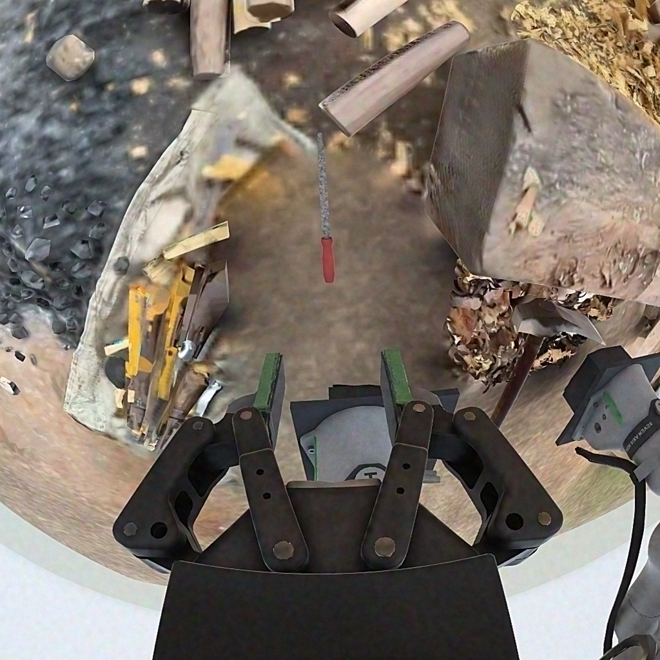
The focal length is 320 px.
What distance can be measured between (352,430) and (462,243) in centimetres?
26.9

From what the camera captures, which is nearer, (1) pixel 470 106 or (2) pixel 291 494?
(2) pixel 291 494

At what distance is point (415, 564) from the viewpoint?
6.8 cm

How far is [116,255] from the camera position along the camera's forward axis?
340 mm

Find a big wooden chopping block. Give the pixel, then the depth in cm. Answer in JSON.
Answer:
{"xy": [515, 200], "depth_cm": 22.7}

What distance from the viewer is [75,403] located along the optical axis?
487 millimetres

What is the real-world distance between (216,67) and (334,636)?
1.246ft

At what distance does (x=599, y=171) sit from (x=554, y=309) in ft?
0.761

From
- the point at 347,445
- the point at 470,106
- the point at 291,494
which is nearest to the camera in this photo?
the point at 291,494

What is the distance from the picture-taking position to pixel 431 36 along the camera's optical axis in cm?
23.5

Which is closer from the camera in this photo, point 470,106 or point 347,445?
point 470,106

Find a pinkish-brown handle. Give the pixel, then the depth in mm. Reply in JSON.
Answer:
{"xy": [383, 91], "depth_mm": 268}

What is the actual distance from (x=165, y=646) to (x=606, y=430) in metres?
0.723

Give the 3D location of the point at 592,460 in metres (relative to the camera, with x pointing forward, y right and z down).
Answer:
(0.480, 0.545, 0.271)

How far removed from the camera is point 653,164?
186 millimetres

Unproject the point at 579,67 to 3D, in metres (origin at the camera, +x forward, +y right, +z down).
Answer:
(0.148, 0.209, -0.220)

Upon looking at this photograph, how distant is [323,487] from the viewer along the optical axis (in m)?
0.093

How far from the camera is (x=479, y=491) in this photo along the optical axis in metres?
0.098

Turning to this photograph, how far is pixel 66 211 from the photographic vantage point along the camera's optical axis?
0.285 metres

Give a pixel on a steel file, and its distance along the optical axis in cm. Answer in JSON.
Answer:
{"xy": [326, 247], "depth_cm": 40.7}
